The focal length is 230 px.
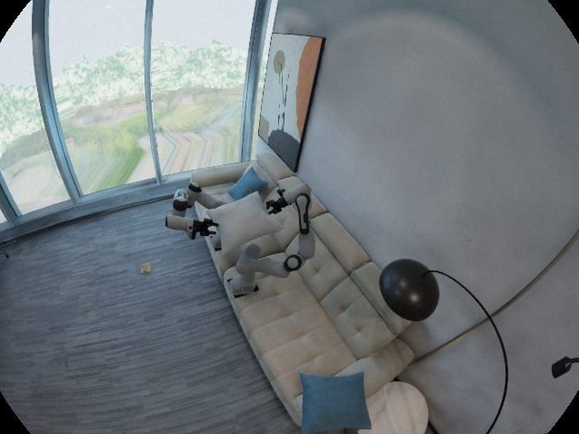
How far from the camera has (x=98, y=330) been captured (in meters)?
1.497

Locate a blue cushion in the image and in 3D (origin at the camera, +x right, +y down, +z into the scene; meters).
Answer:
(334, 394), at (0.265, 1.035, 1.062)

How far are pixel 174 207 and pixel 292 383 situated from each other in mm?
1403

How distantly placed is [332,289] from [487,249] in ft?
3.843

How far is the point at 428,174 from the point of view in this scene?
46.36 inches

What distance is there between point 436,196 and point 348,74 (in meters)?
1.081

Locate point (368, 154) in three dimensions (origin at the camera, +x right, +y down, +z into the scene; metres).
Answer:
(0.564, -0.444, 1.554)

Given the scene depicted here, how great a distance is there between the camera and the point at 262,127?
9.481ft

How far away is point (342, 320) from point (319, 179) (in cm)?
125.4

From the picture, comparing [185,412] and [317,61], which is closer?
[185,412]

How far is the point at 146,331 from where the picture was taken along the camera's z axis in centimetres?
165.9

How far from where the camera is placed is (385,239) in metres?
1.588

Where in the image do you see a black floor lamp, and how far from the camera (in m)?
(402,293), 0.981 m

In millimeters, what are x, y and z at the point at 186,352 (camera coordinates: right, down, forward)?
(-881, 1167, 1628)

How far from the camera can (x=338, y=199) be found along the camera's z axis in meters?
1.964

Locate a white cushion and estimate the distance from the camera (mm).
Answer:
[251, 216], 1455 mm

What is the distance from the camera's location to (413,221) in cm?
134.9

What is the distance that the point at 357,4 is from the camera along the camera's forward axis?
1.140 meters

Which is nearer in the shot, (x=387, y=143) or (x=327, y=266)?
(x=387, y=143)

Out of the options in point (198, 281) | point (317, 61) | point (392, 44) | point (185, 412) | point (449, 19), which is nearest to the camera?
point (449, 19)
